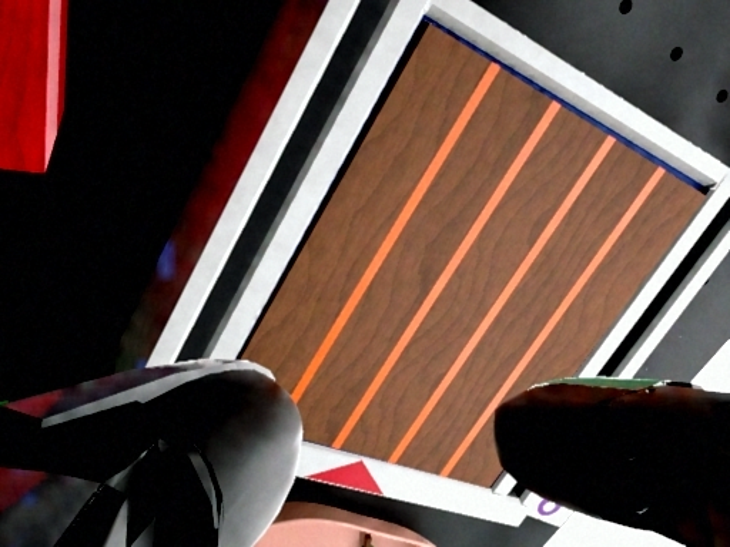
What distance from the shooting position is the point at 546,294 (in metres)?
0.237

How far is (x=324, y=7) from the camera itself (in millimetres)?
176

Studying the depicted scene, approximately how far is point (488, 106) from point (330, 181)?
0.049 m

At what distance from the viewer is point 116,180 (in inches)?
8.96

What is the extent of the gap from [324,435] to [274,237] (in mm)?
76

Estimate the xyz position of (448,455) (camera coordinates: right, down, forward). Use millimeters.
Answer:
(30, 66, 260)

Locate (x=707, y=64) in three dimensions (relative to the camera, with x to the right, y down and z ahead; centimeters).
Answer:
(12.7, -7.8, 26.7)

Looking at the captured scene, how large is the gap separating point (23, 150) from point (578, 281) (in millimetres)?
169

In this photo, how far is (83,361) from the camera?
0.254 m

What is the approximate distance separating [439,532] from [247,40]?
248 mm

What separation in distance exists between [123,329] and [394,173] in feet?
0.384

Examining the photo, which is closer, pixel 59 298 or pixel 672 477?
pixel 672 477

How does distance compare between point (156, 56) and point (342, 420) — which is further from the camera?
point (342, 420)

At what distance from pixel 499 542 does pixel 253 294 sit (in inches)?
9.09

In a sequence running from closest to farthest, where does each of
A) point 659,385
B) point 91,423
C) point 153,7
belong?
point 91,423 → point 659,385 → point 153,7

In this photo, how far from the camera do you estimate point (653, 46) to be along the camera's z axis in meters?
0.257

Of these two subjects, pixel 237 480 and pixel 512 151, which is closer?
pixel 237 480

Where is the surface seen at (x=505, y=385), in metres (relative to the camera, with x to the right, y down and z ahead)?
(0.049, 0.039, 0.252)

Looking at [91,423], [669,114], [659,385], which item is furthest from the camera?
[669,114]

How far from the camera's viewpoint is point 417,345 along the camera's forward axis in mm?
232

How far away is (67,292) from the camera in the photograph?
24.1 centimetres

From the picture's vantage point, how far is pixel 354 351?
0.743 ft

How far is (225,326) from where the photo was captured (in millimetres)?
210
